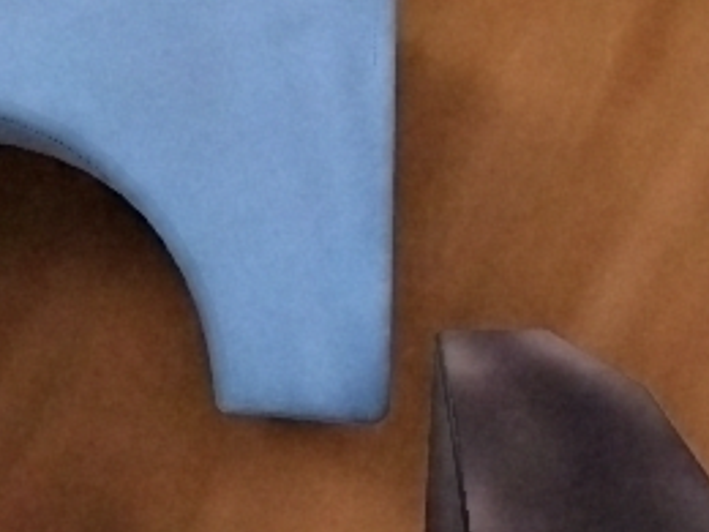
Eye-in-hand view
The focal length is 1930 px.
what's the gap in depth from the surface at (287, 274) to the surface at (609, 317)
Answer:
The gap is 3.0 cm.
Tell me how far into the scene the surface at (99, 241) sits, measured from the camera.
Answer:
Approximately 14.9 cm.
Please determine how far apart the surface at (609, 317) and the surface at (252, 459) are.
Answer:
Close to 3.0 cm.
